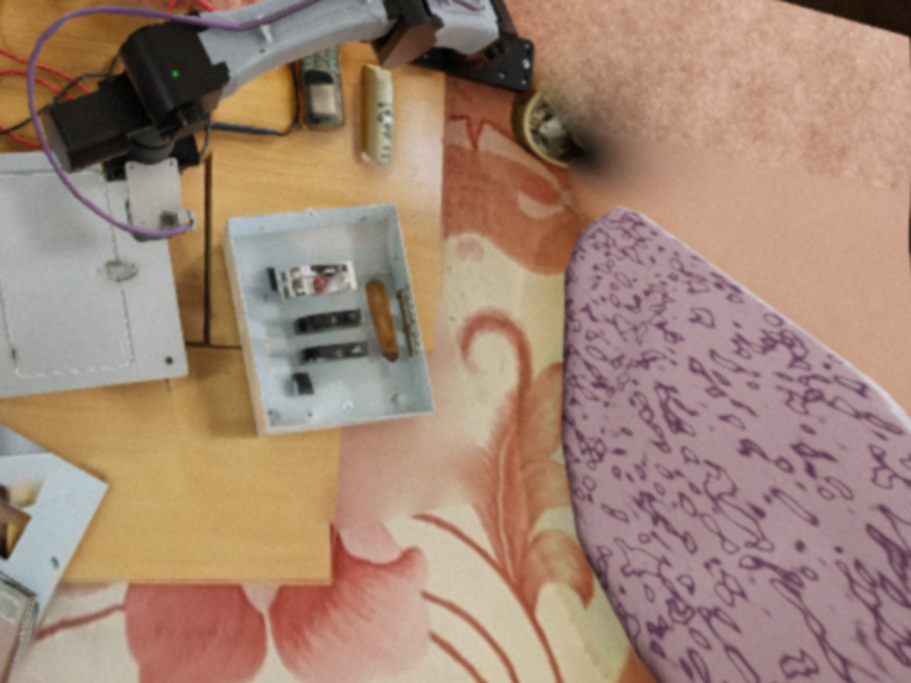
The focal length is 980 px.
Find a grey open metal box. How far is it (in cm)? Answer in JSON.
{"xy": [296, 345], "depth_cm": 124.1}
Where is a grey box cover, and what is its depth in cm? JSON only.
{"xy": [11, 300], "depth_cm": 107.3}
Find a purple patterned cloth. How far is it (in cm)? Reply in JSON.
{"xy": [768, 459], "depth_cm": 139.5}
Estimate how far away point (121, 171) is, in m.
0.993
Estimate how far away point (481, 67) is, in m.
1.302
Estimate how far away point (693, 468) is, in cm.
134.7
